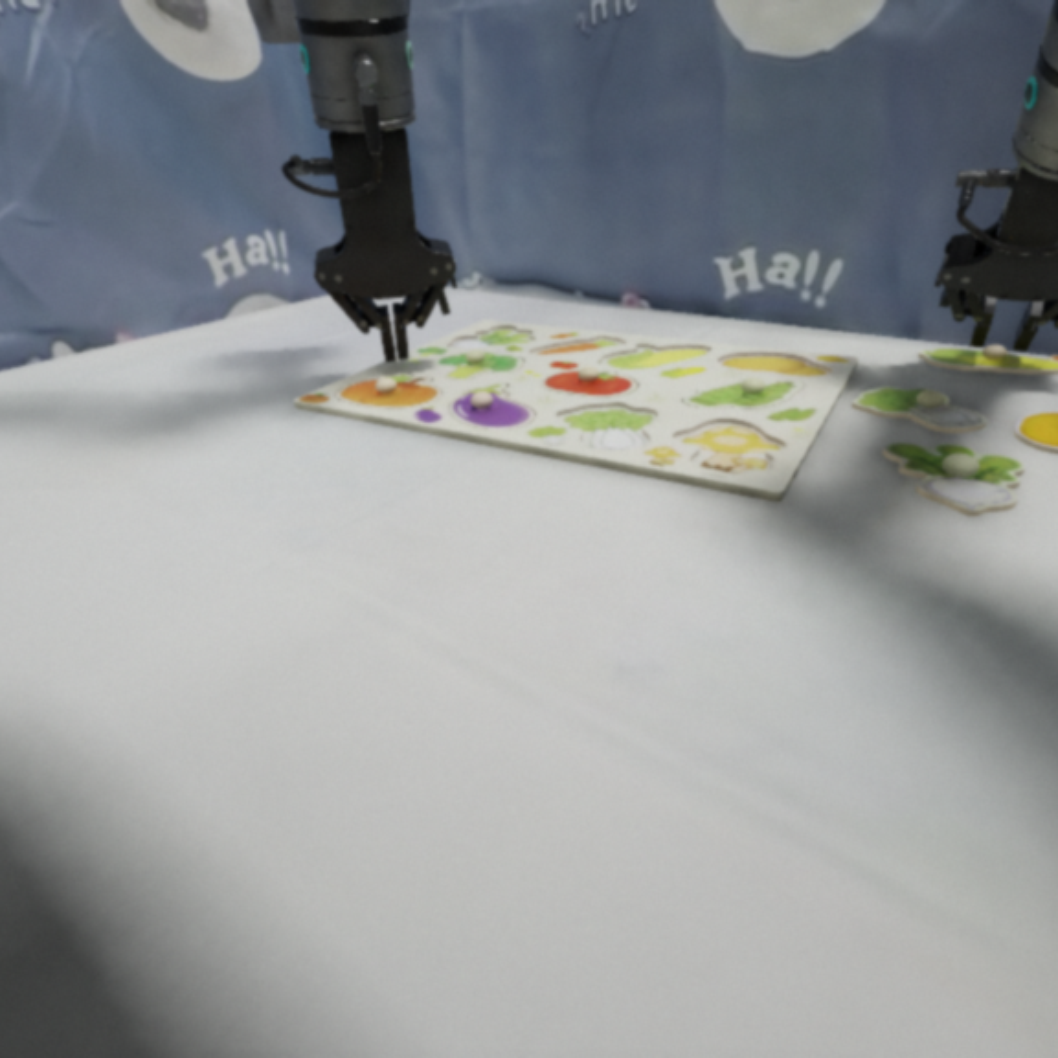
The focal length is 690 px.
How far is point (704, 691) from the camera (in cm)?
20.3
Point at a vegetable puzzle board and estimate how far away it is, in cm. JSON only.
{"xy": [787, 438], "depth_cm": 34.8}
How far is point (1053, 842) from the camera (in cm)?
15.7
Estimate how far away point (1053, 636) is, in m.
0.217
